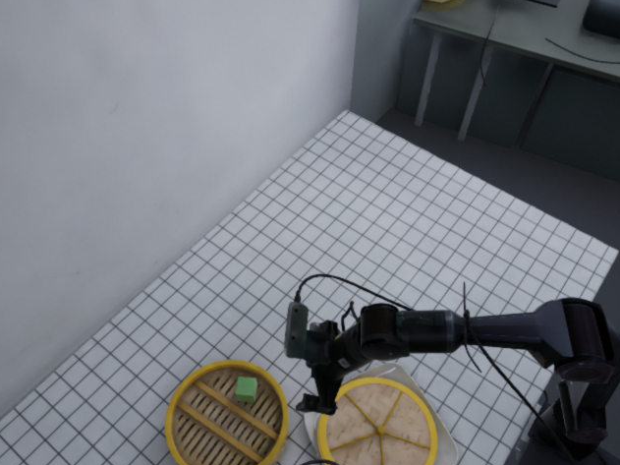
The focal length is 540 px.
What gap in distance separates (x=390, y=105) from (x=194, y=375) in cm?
196.5

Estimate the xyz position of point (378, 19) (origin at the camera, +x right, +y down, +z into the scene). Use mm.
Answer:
(264, -817, 2095)

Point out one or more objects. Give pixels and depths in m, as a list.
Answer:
- bamboo steamer basket (205, 375): 1.033 m

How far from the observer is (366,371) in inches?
41.84

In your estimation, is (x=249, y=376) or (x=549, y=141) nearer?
(x=249, y=376)

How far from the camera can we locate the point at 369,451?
948mm

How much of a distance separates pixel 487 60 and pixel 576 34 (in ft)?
1.11

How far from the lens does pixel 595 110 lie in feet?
7.21

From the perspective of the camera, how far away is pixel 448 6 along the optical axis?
7.253ft

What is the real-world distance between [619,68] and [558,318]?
1702 mm

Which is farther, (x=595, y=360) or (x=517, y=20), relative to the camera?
(x=517, y=20)

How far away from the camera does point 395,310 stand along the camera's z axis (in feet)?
2.39

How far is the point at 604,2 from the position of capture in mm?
2043

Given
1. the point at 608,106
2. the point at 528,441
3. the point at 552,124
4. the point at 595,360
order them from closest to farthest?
the point at 595,360 < the point at 528,441 < the point at 608,106 < the point at 552,124

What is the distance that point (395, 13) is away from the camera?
85.91 inches

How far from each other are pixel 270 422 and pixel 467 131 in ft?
6.37

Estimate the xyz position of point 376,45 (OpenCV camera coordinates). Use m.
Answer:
(0.269, -0.752, 2.198)

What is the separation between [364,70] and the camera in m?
2.22
